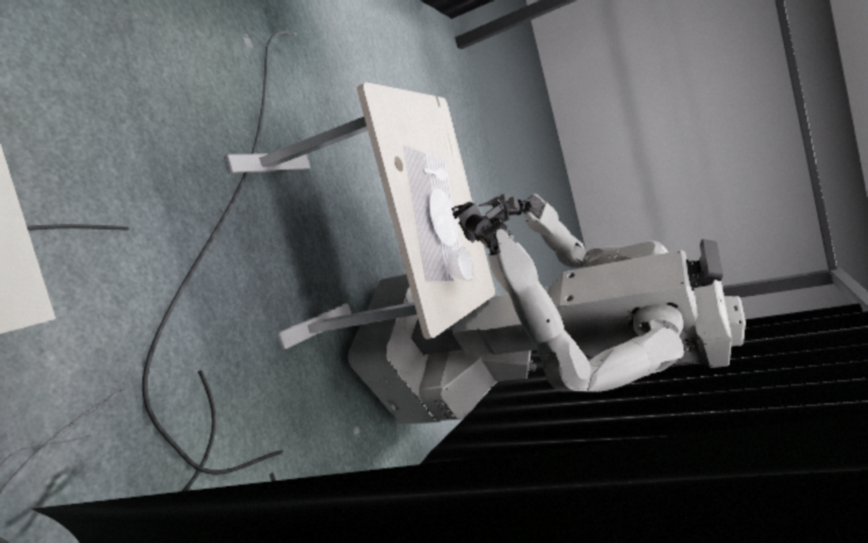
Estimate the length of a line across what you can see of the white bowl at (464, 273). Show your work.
Physical size ≈ 11.3 cm
Opposite edges: (459, 247), (459, 281)
Size in the image = 281 − 247 = 34 px
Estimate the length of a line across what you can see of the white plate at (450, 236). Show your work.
Physical size ≈ 20.3 cm
Opposite edges: (434, 188), (451, 245)
Size in the image = √((451 − 434)² + (245 − 188)²) = 59 px
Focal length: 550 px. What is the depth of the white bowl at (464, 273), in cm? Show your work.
Distance = focal length × physical size / size in the image = 550 × 11.3 / 34 = 182.8 cm
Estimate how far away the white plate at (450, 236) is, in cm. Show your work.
Distance = focal length × physical size / size in the image = 550 × 20.3 / 59 = 189.2 cm
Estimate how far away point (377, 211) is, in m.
2.725
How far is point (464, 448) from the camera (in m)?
2.301
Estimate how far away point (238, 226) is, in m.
1.915
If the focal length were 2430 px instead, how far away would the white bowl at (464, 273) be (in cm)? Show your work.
Distance = focal length × physical size / size in the image = 2430 × 11.3 / 34 = 807.6 cm
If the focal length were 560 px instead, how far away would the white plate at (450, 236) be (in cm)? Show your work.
Distance = focal length × physical size / size in the image = 560 × 20.3 / 59 = 192.7 cm
